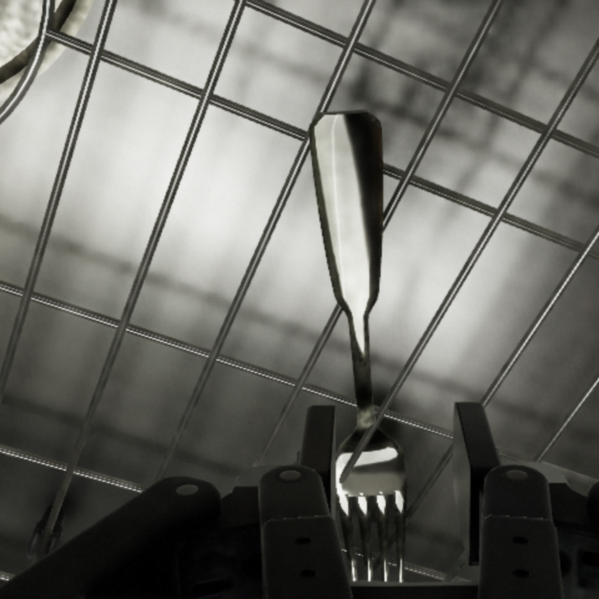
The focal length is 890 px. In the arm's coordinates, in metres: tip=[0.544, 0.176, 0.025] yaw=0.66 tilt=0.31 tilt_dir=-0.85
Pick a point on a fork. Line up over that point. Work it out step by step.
Fork: pixel (352, 265)
Where the gripper would land: (382, 281)
Gap right in the image: about -0.009 m
Gap up in the image: about 0.024 m
Image right, in the arm's axes = (cos(yaw), sin(yaw)) = (cos(0.66), sin(0.66)) = (0.790, 0.613)
Image up, in the arm's axes = (-sin(yaw), cos(yaw)) = (-0.613, 0.790)
Move = gap right * image right + gap up * image up = -0.009 * (0.790, 0.613) + 0.024 * (-0.613, 0.790) = (-0.022, 0.013) m
Goal = tip + move = (0.544, 0.176) + (-0.022, 0.013) = (0.522, 0.189) m
Length of the move = sqrt((-0.022)^2 + 0.013^2) = 0.026 m
Already lined up (within 0.02 m)? 0.026 >= 0.02, so no
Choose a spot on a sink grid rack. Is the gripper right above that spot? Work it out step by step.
Sink grid rack: pixel (43, 545)
Where the gripper would land: (382, 281)
Gap right in the image: about -0.116 m
Gap up in the image: about -0.090 m
Image right, in the arm's axes = (cos(yaw), sin(yaw)) = (cos(0.66), sin(0.66)) = (0.790, 0.613)
Image up, in the arm's axes = (-sin(yaw), cos(yaw)) = (-0.613, 0.790)
Move = gap right * image right + gap up * image up = -0.116 * (0.790, 0.613) + (-0.090) * (-0.613, 0.790) = (-0.036, -0.142) m
Goal = tip + move = (0.544, 0.176) + (-0.036, -0.142) = (0.508, 0.034) m
Length of the move = sqrt((-0.036)^2 + (-0.142)^2) = 0.146 m
Lined up (within 0.02 m)? 0.146 >= 0.02, so no
